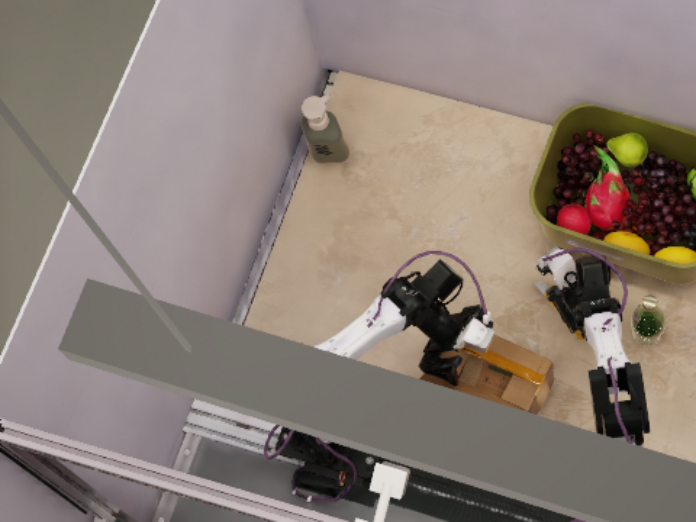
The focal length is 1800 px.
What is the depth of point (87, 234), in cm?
278.5
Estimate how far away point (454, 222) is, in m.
3.658
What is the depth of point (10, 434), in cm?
258.4
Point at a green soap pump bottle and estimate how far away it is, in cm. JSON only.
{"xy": [334, 151], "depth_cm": 365.8}
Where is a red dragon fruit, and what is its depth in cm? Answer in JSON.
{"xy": [602, 200], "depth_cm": 353.4}
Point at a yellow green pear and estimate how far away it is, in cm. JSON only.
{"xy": [628, 152], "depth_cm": 354.4}
